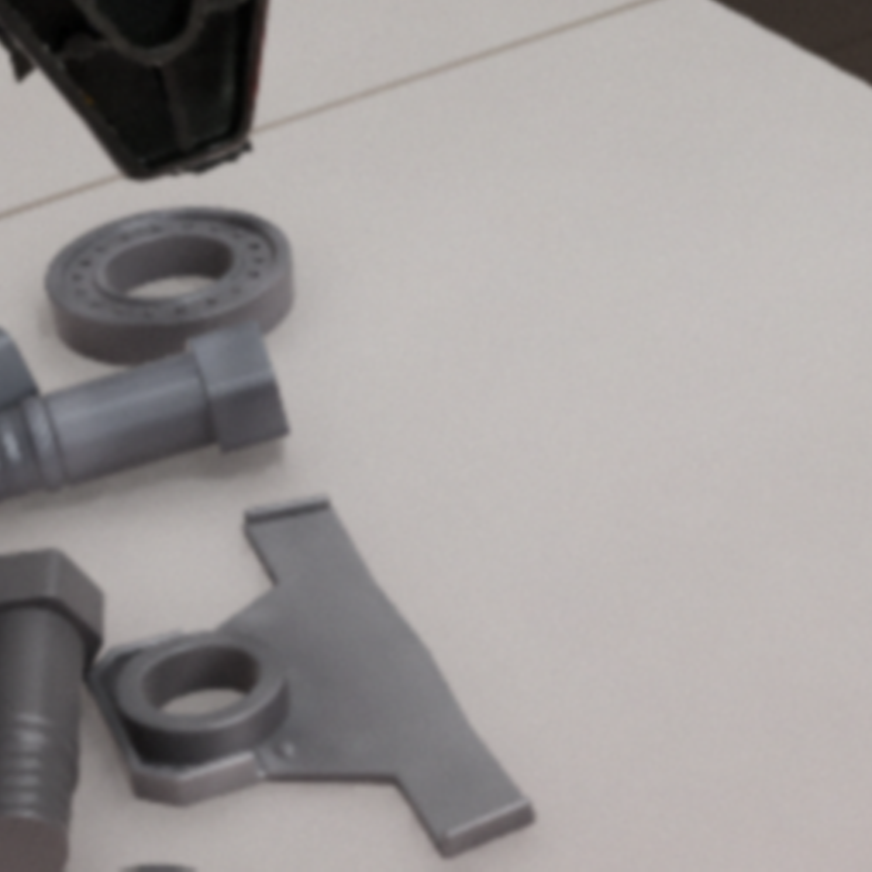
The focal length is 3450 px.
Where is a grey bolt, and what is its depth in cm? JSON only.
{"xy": [22, 784], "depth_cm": 44.3}
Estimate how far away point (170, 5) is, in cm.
34.6
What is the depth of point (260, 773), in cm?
46.1
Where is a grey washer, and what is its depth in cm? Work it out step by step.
Position in the image: (263, 287)
Endpoints: (52, 310), (292, 253)
Size in the image = √((292 - 52)² + (310 - 253)²) = 247 px
Physical size ≈ 4.1 cm
Depth = focal length · physical size / size in the image = 3450 · 4.1 / 247 = 57.3 cm
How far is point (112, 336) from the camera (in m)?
0.560
